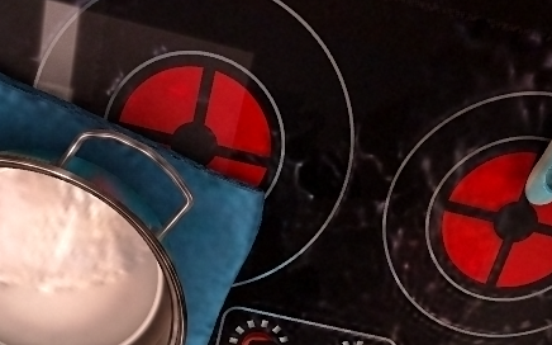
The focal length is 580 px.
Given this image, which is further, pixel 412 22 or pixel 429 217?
pixel 429 217

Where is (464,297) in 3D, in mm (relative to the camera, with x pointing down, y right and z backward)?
(46, 69, -212)

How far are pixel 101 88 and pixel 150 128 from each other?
2.0 centimetres

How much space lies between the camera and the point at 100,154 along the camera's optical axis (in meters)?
0.188

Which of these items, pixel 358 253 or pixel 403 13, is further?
pixel 358 253

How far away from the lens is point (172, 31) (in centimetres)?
18.3

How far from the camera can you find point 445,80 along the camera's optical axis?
187 mm

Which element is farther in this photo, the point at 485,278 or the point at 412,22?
the point at 485,278

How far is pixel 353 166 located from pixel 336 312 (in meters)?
0.056

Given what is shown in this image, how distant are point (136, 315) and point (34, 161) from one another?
0.073 metres

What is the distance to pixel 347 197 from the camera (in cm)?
20.0

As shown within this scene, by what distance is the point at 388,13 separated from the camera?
18.1 centimetres

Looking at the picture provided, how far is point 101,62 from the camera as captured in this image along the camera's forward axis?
186 mm

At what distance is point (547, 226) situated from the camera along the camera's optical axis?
203 millimetres

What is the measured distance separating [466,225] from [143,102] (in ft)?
0.384

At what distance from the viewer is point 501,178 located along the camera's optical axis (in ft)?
0.647

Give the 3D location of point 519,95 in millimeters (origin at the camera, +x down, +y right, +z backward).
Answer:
(-25, 78, -189)
